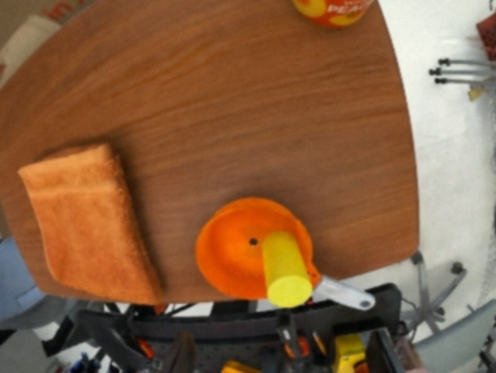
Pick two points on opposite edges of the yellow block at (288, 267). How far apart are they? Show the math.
Actual size ~ 2.7 cm
Opposite edges: (265, 275), (303, 263)
Size in pixels = sqrt((303 - 265)**2 + (275 - 263)**2) = 40 px
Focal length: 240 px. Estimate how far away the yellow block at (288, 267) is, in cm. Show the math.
Depth = focal length * actual size / size in pixels = 240 * 2.7 / 40 = 16.2 cm
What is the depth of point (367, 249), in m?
0.204
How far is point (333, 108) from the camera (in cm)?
18.0
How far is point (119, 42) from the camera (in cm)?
16.8
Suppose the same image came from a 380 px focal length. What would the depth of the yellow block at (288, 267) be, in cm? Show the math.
Depth = focal length * actual size / size in pixels = 380 * 2.7 / 40 = 25.6 cm
